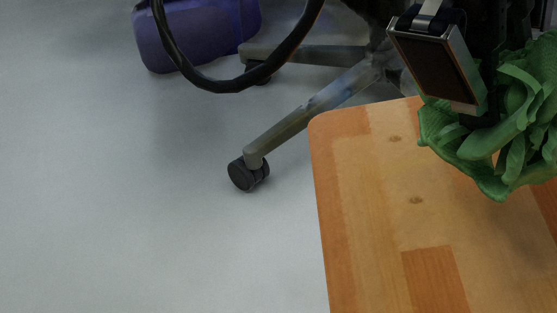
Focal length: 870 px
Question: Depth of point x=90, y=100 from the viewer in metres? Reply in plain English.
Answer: The distance between the lens and point x=90, y=100 is 1.97 m.

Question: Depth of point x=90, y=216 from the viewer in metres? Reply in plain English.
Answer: The distance between the lens and point x=90, y=216 is 1.60 m.

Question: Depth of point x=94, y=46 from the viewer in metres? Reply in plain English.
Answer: The distance between the lens and point x=94, y=46 is 2.20 m.

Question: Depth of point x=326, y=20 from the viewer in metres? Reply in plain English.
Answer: The distance between the lens and point x=326, y=20 is 2.09 m.

